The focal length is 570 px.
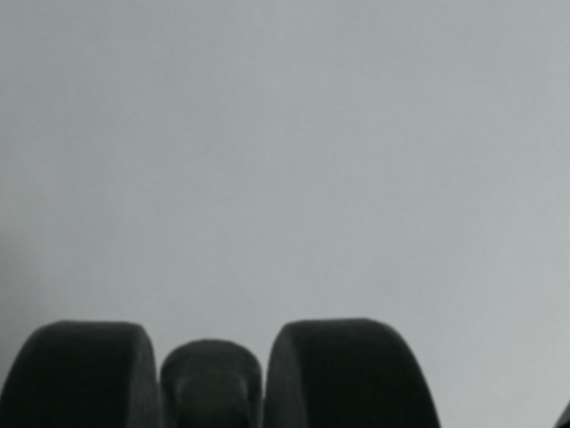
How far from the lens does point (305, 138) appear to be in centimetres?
17.3

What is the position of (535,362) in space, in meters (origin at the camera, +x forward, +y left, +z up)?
(0.424, -0.206, -0.117)

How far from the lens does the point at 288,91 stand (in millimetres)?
161

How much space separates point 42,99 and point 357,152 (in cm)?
10.5

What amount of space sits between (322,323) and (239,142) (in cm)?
9.7

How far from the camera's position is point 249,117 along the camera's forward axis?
0.158m

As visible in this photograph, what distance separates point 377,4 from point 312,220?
0.242ft

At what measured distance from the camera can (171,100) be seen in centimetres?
14.2

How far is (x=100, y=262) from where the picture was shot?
0.154 meters

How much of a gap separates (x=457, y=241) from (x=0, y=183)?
0.645ft

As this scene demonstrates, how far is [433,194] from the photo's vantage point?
0.225 metres

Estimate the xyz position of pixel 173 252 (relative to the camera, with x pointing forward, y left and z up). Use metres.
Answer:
(0.167, 0.033, -0.012)

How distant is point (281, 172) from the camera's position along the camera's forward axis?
0.175 meters

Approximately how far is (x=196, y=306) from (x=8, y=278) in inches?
2.51

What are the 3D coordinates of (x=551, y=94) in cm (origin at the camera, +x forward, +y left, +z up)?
(24.3, -12.6, 5.3)

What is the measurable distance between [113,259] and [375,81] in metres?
0.098

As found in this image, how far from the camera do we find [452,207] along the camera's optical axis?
23.8cm

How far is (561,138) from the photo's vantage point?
10.53 inches
